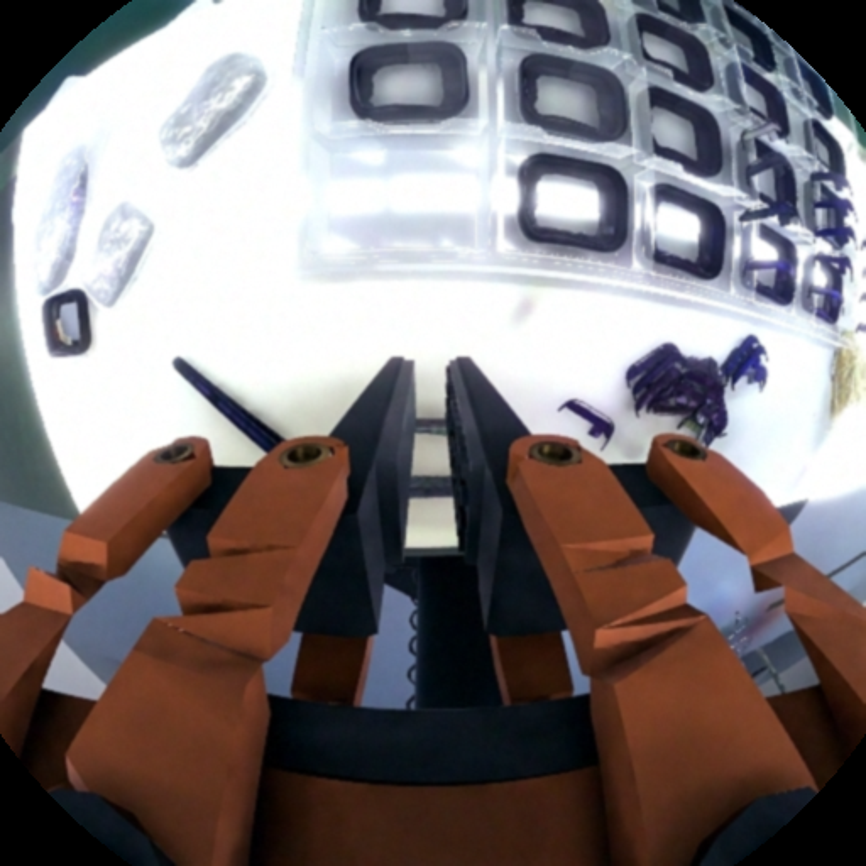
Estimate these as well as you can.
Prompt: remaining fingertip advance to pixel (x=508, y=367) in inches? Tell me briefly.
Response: Roughly 2.9 inches.

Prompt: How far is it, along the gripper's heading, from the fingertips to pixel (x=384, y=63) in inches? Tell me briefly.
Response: Pixel (x=384, y=63) is 2.6 inches ahead.

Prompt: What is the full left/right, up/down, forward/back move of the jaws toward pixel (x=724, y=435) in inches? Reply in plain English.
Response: Estimate: 8.0 inches to the right, 1.9 inches down and 2.8 inches forward.

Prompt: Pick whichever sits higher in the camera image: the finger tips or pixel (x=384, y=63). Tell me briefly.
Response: In the camera image, pixel (x=384, y=63) appears higher than the finger tips.

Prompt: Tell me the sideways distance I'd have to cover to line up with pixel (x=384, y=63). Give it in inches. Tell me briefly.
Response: Approximately 0.9 inches to the left.

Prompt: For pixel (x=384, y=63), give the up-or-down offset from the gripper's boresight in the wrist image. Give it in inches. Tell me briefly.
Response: Estimate: 5.9 inches up.

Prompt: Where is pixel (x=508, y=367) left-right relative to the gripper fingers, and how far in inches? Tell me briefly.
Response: From here, 1.6 inches to the right.

